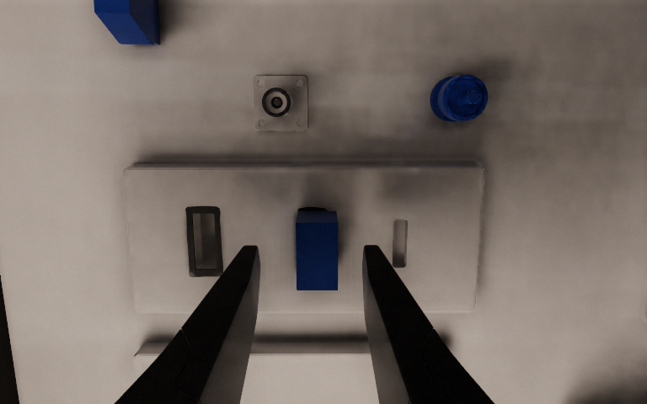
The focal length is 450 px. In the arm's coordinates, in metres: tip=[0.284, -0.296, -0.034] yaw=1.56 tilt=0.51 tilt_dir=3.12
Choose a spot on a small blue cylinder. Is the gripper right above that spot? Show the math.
Small blue cylinder: at (463, 96)
Spot straight below the gripper: (312, 234)
Error right in the image ~ 0.045 m
Error up in the image ~ 0.046 m
Image right, in the arm's axes = (cos(yaw), sin(yaw)) = (cos(1.56), sin(1.56)) = (0.011, 1.000)
Image up, in the arm's axes = (-sin(yaw), cos(yaw)) = (-1.000, 0.011)
Move = error right * image right + error up * image up = 0.045 * (0.011, 1.000) + 0.046 * (-1.000, 0.011) = (-0.046, 0.046) m
Target = tip + move = (0.284, -0.296) + (-0.046, 0.046) = (0.238, -0.250) m
Length of the move = sqrt((-0.046)**2 + 0.046**2) = 0.065 m
Lined up (within 0.02 m)? 0.065 >= 0.02, so no
